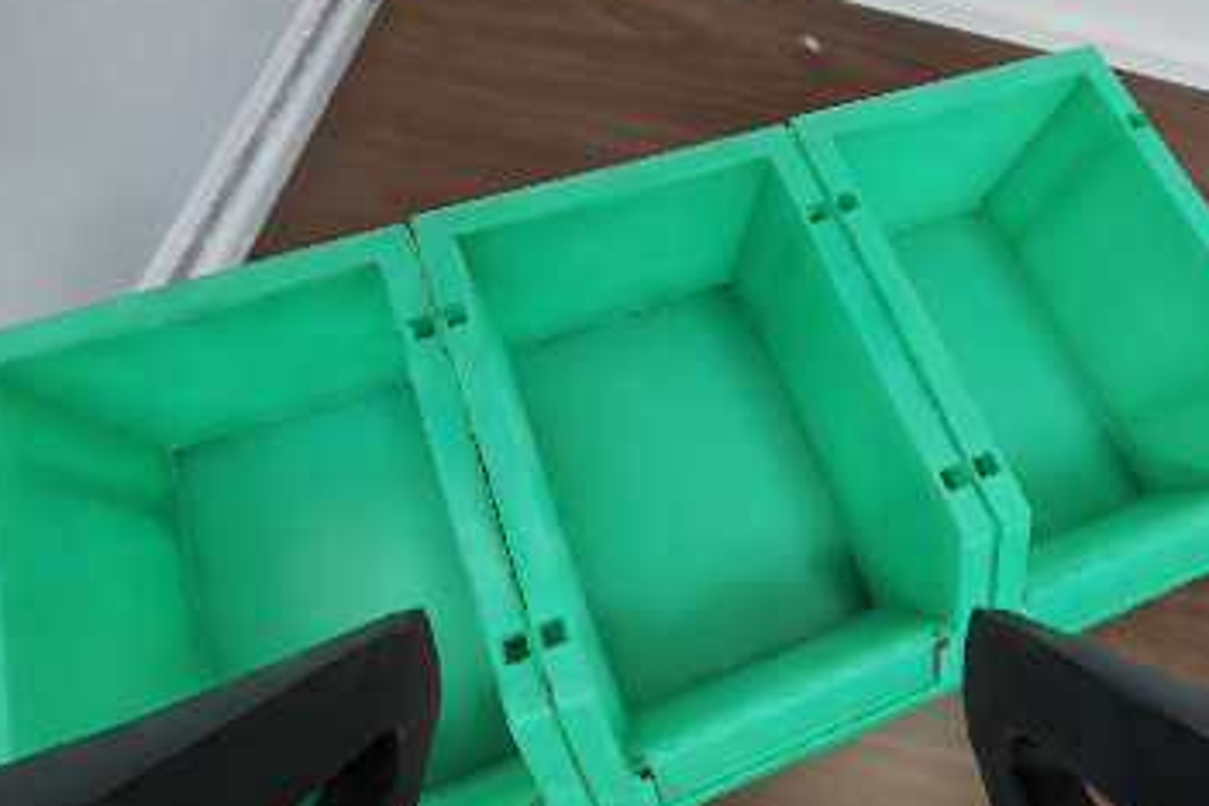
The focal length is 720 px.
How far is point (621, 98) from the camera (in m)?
0.33
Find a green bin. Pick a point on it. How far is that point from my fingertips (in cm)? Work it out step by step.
Where the fingertips would meet: at (705, 660), depth ≈ 8.7 cm
Green bin: at (1186, 373), depth ≈ 25.1 cm
Forward = object depth - fingertip depth = 25.1 - 8.7 = 16.4 cm
Right of the fingertips ≈ 17.0 cm
Down from the fingertips ≈ -4.1 cm
Total distance = √(forward² + right² + down²) = √(16.4² + 17.0² + (-4.1)²) = 24.0 cm
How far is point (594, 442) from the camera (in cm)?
26.9
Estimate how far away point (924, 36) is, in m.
0.36
